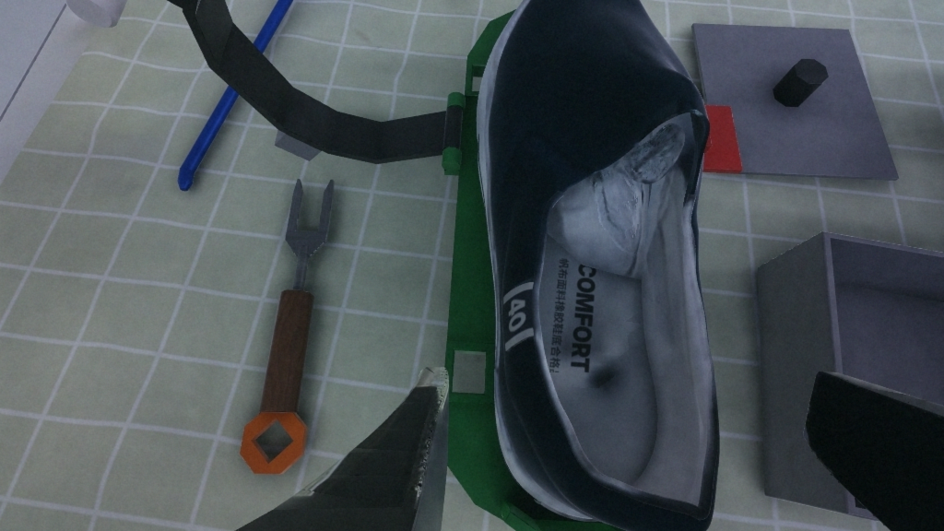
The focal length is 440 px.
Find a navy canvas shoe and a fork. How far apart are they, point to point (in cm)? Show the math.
Navy canvas shoe: at (582, 115), depth ≈ 16.1 cm
Fork: at (285, 348), depth ≈ 22.5 cm
Difference in the image plane ≈ 16.8 cm
Depth difference = 22.5 − 16.1 = 6.4 cm
Distance = √(difference in the image plane² + depth difference²) = √(16.8² + 6.4²) = 18.0 cm
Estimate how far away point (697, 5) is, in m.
0.337
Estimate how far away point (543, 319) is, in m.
0.183
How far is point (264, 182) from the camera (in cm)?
27.9
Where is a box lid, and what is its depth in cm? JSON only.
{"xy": [782, 112], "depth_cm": 29.0}
